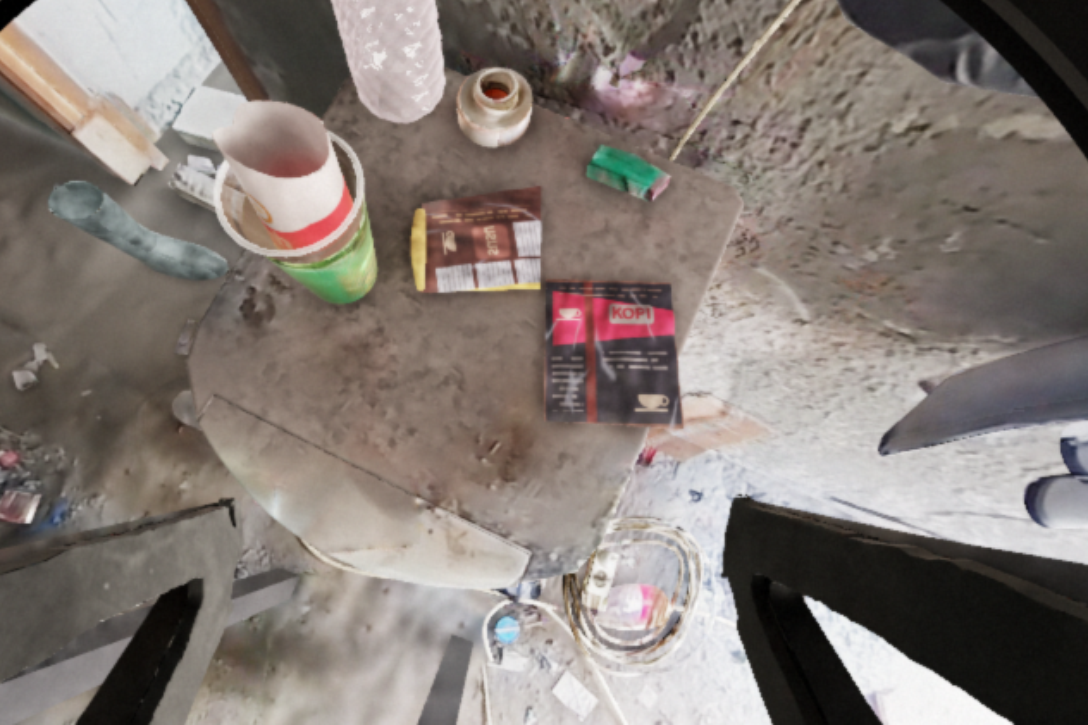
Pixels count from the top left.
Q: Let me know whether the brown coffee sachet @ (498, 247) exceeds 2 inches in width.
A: Yep
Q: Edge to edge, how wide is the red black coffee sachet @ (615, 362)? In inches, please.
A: 3.4
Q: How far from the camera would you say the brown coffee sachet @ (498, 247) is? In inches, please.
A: 14.8
